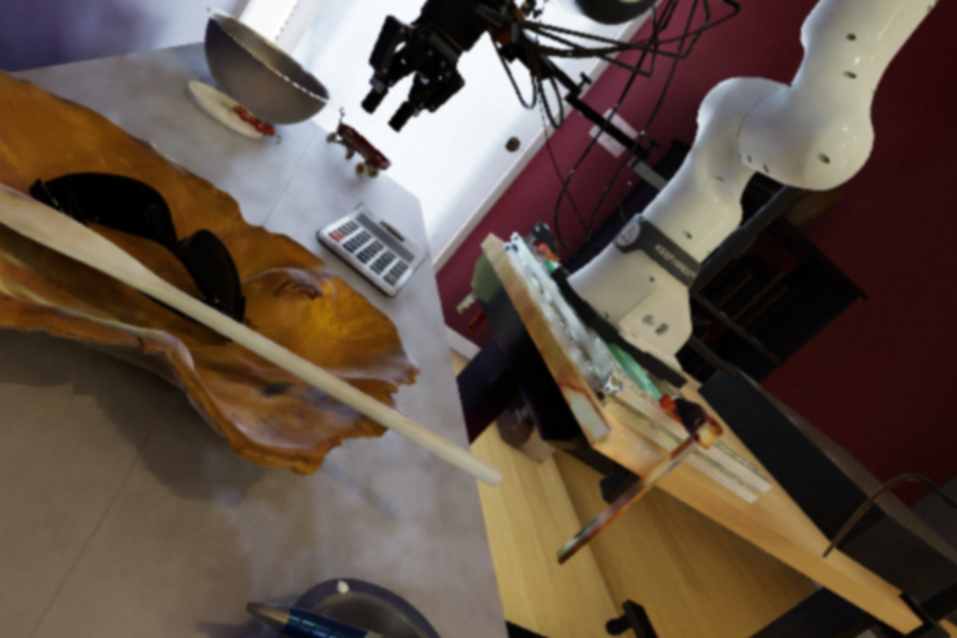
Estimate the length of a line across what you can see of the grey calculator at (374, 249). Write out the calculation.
Real size: about 10.0 cm
Edge pixels: (338, 220), (409, 278)
Size in pixels = sqrt((409 - 338)^2 + (278 - 220)^2) = 92 px
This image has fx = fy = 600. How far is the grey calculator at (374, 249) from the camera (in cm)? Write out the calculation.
Distance from the camera = focal length * real size / size in pixels = 600 * 10.0 / 92 = 65.2 cm
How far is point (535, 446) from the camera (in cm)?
245.7
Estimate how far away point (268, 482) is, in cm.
30.4
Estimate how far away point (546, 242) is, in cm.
116.1
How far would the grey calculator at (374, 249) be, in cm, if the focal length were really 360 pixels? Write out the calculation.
Distance from the camera = focal length * real size / size in pixels = 360 * 10.0 / 92 = 39.1 cm
